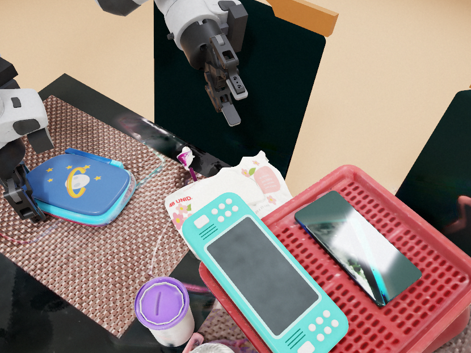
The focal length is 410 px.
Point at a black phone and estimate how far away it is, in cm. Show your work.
Pixel: (335, 236)
Edges: (312, 202), (402, 292)
Size in pixels = √((402 - 312)² + (292 - 202)²) = 127 px
Real size ≈ 15.9 cm
Depth = focal length · real size / size in pixels = 410 · 15.9 / 127 = 51.3 cm
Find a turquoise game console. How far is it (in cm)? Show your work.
Pixel: (309, 324)
Edges: (235, 304), (294, 258)
Size in pixels = √((294 - 235)² + (304 - 258)²) = 75 px
Real size ≈ 8.9 cm
Depth = focal length · real size / size in pixels = 410 · 8.9 / 75 = 48.7 cm
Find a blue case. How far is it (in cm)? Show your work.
Pixel: (63, 192)
Edges: (28, 172), (128, 201)
Size in pixels = √((128 - 28)² + (201 - 172)²) = 104 px
Real size ≈ 17.6 cm
Depth = focal length · real size / size in pixels = 410 · 17.6 / 104 = 69.4 cm
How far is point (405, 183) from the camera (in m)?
0.798
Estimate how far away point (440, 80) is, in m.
2.004
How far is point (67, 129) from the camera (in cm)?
79.4
